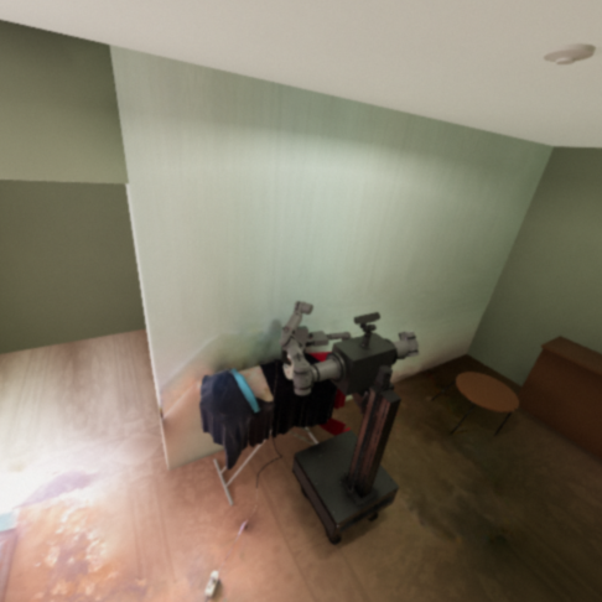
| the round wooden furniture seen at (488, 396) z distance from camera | 2.82 metres |
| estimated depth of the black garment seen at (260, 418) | 1.90 metres |
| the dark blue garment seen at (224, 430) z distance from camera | 1.79 metres |
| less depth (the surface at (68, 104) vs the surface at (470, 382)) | The surface at (68, 104) |
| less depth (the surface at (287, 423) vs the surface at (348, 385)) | The surface at (348, 385) |
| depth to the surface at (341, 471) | 2.06 metres |
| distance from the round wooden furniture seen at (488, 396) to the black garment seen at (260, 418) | 2.19 metres |
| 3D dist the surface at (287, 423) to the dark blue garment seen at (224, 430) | 0.50 metres |
